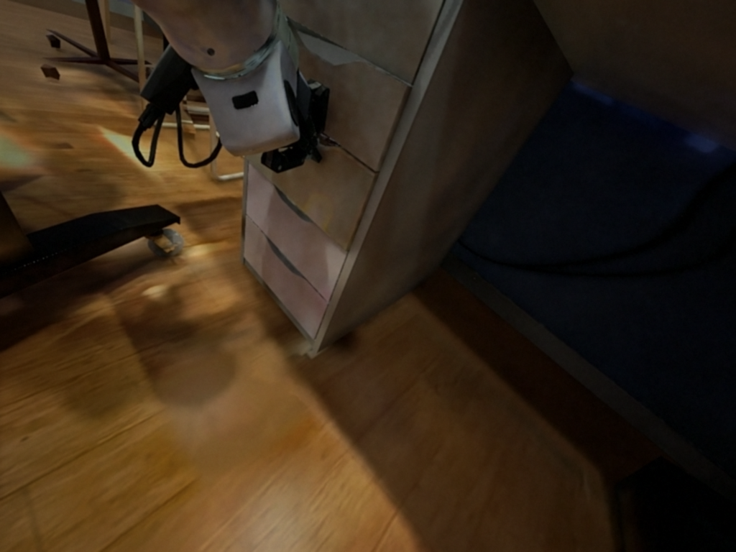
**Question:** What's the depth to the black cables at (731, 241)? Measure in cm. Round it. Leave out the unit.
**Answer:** 64

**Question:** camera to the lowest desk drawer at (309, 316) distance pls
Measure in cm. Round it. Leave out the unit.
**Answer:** 63

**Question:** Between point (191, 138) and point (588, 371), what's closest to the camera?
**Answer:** point (588, 371)

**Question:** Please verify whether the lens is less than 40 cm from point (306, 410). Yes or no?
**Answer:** No.

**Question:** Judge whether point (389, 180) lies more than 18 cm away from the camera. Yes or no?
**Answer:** Yes.

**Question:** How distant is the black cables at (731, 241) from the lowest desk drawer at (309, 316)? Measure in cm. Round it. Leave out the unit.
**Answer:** 102

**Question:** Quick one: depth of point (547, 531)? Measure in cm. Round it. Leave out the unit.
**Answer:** 57

